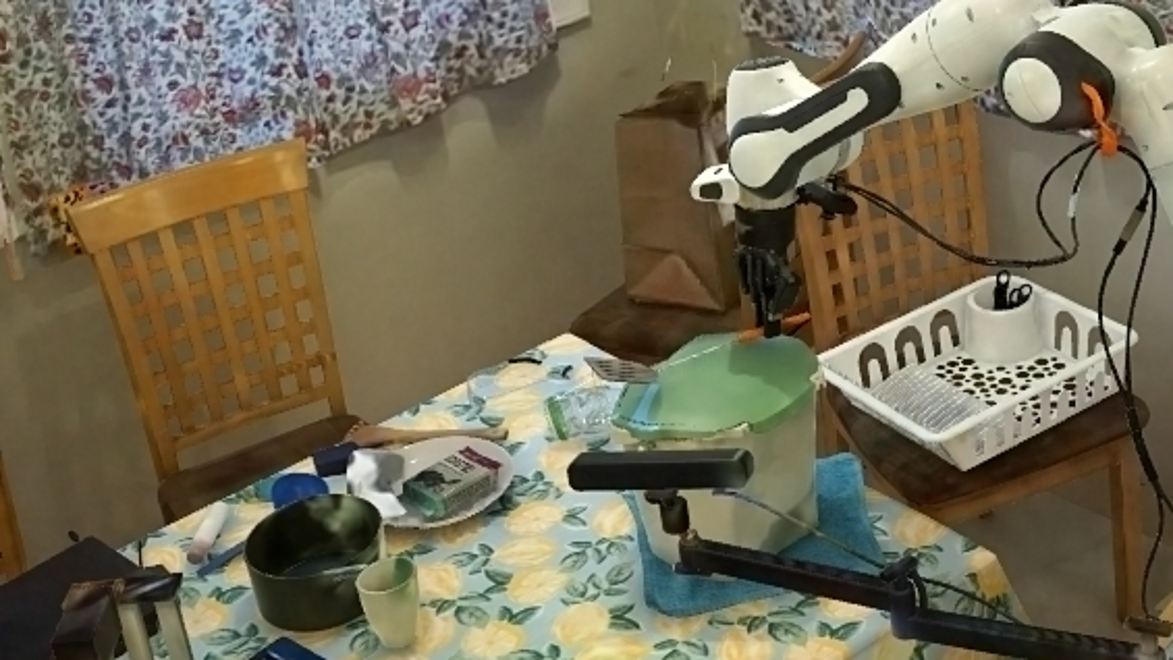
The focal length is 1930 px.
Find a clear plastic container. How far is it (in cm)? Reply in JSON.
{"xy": [567, 405], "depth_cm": 272.9}
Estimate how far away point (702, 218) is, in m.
3.654
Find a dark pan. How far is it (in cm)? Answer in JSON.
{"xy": [329, 546], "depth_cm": 256.5}
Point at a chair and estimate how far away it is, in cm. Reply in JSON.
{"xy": [106, 221], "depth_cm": 331.1}
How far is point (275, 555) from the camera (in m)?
2.528
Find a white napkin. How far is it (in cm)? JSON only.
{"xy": [372, 476], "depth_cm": 268.5}
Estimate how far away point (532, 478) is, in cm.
268.3
